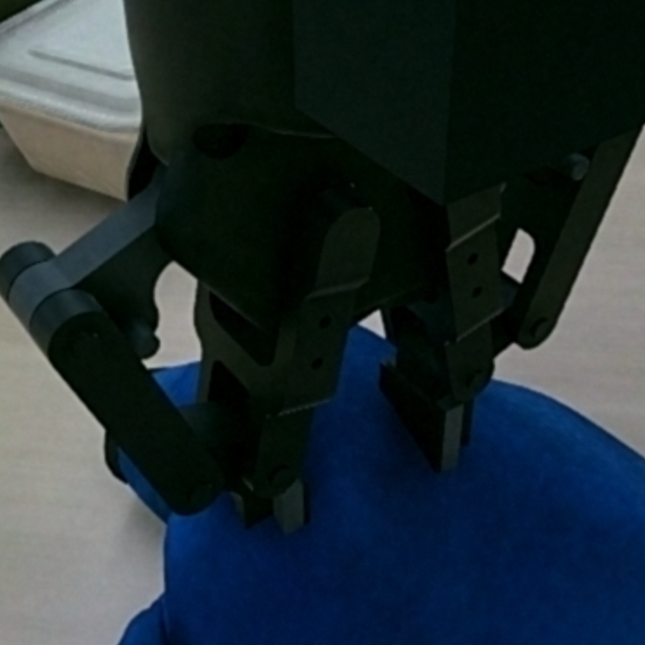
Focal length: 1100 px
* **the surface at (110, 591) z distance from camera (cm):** 31.7
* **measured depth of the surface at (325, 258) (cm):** 18.4
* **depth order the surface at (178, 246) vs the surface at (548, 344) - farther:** surface at (548, 344)
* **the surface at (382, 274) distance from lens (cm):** 20.8
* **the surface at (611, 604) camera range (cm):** 27.1
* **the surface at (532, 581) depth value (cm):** 26.6
